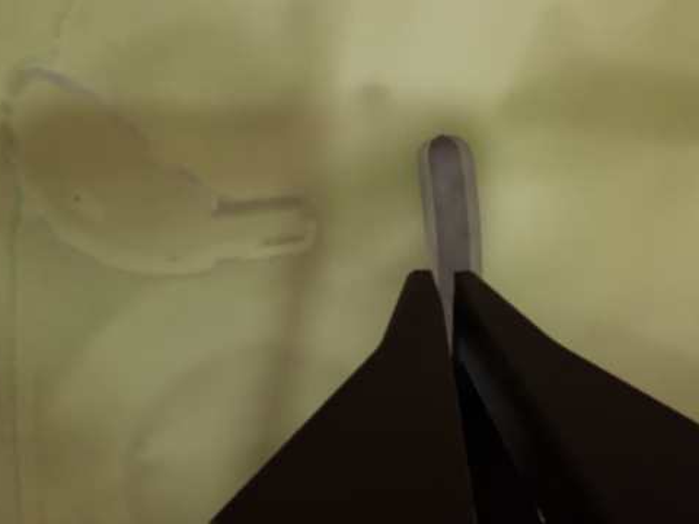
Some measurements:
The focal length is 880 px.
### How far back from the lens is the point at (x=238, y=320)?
0.166 m.

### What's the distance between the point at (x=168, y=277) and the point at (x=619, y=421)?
0.104 m.

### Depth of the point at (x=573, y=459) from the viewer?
0.072 m.

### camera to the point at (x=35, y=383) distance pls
0.169 m.

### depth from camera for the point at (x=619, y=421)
0.079 m.

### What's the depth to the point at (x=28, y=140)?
0.156 m.

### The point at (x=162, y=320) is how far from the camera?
0.166 m.

